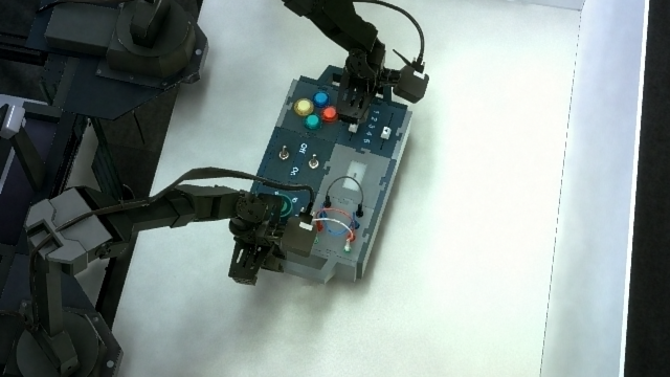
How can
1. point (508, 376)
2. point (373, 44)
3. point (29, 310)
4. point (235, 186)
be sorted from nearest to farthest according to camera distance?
point (29, 310), point (373, 44), point (508, 376), point (235, 186)

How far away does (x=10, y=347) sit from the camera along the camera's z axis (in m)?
1.787

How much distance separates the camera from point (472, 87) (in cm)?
215.8

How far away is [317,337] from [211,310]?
18.6 cm

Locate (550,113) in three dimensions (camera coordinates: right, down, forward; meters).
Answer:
(0.395, -0.137, 2.136)

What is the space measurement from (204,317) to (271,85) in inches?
18.27

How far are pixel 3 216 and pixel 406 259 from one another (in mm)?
689

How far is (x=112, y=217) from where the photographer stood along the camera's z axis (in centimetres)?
150.5

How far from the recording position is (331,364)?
6.343ft

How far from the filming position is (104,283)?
253.2 cm

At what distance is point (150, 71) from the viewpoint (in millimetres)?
2017

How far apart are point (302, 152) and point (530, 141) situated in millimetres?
426

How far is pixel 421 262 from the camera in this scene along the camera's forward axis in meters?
2.011

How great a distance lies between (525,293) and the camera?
1988mm

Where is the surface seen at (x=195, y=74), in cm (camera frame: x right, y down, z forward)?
(-24.6, -20.0, 204.5)

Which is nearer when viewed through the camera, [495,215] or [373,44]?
[373,44]

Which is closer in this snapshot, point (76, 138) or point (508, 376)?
point (508, 376)

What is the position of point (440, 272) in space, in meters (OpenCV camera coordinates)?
(0.181, 0.145, 2.003)

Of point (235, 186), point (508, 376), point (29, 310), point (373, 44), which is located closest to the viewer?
point (29, 310)

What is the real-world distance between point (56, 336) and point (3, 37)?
667mm

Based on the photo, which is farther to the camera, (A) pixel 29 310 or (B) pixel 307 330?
(B) pixel 307 330

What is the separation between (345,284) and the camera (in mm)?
1994

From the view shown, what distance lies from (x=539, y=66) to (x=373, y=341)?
0.624m
